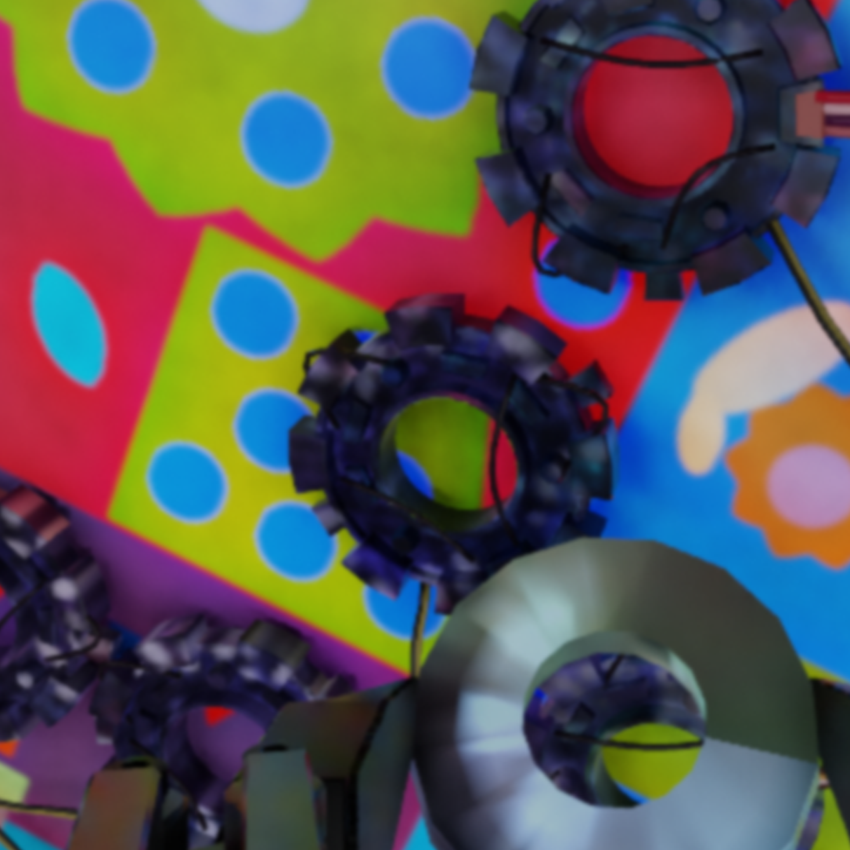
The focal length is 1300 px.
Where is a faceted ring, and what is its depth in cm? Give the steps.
Pixel: (498, 815)
Edge pixels: (416, 713), (814, 713)
Apparent size = 814 - 416 = 398 px
Real size ≈ 5.8 cm
Distance = focal length * real size / apparent size = 1300 * 5.8 / 398 = 18.9 cm
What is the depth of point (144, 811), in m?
0.106
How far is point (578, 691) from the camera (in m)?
0.254
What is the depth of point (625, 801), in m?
0.270
